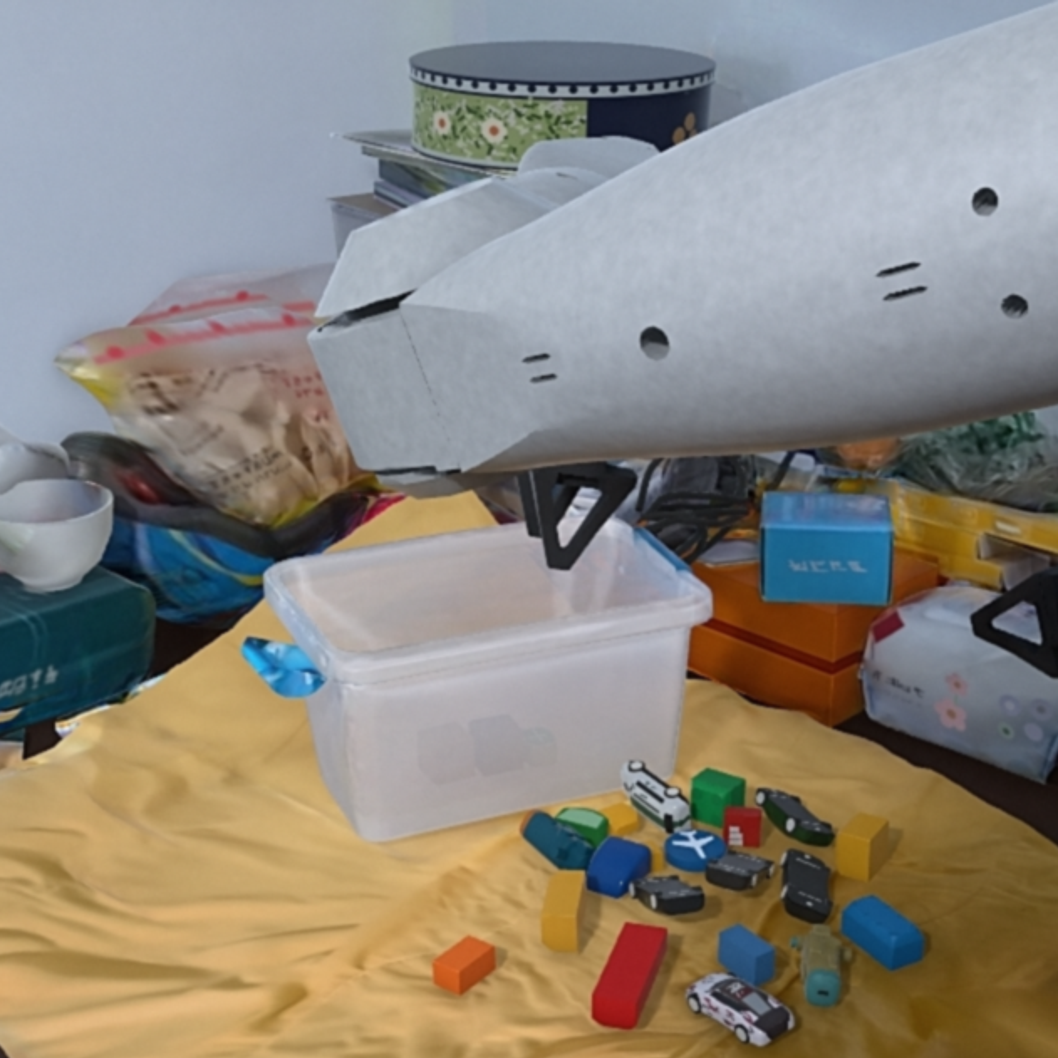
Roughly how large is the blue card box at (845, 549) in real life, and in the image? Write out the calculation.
True span ≈ 9.7 cm
Edge pixels: (759, 546), (893, 551)
Span in pixels = √((893 - 759)² + (551 - 546)²) = 134 px
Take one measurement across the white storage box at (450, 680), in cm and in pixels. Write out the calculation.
True span ≈ 25.7 cm
Edge pixels: (305, 705), (689, 639)
Span in pixels = √((689 - 305)² + (705 - 639)²) = 390 px
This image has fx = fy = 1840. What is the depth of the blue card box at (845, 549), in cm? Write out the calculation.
Distance from the camera = focal length · true span / span in pixels = 1840 · 9.7 / 134 = 133.2 cm
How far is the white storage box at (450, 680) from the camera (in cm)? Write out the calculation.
Distance from the camera = focal length · true span / span in pixels = 1840 · 25.7 / 390 = 121.3 cm
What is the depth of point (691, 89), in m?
1.481
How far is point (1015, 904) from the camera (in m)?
1.133
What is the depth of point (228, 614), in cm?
146.8
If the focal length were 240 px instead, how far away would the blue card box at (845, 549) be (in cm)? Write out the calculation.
Distance from the camera = focal length · true span / span in pixels = 240 · 9.7 / 134 = 17.4 cm
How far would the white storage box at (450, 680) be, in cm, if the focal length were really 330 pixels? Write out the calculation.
Distance from the camera = focal length · true span / span in pixels = 330 · 25.7 / 390 = 21.7 cm
